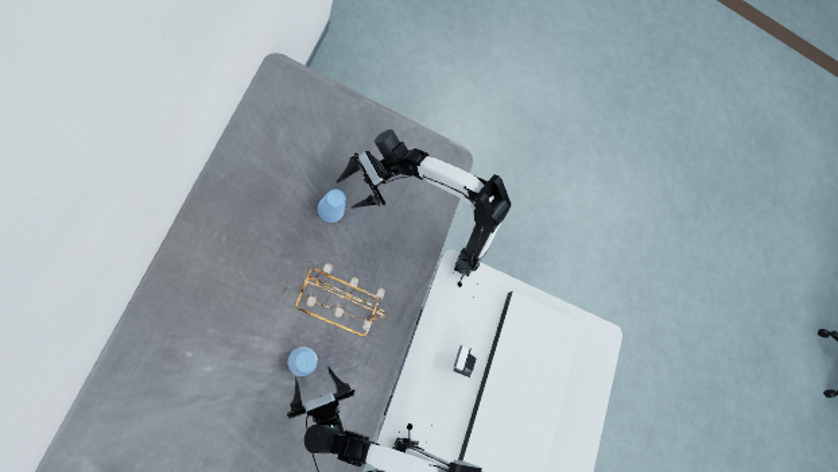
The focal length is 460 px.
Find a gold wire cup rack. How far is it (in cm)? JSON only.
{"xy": [381, 294], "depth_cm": 126.9}
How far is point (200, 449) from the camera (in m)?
1.205
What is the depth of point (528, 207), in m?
2.512
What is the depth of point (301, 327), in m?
1.334
